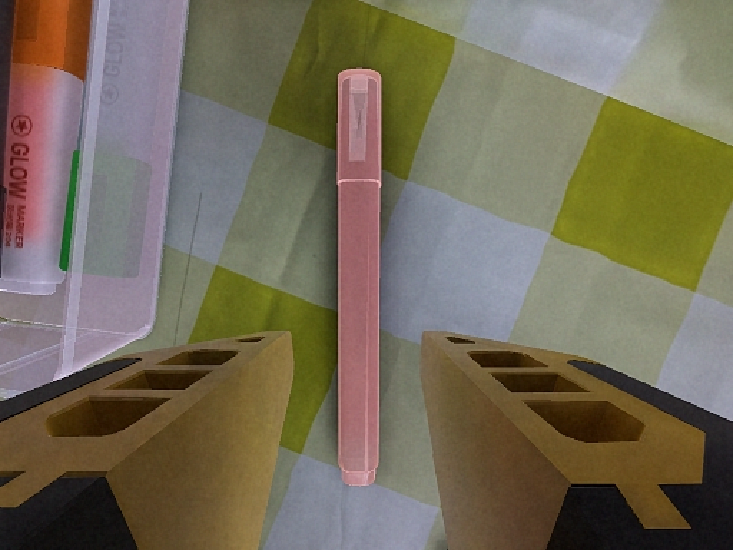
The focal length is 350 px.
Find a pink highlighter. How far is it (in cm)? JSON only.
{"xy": [357, 228], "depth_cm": 11.3}
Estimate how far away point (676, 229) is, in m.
0.126
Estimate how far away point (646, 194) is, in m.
0.126
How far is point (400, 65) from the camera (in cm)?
12.6
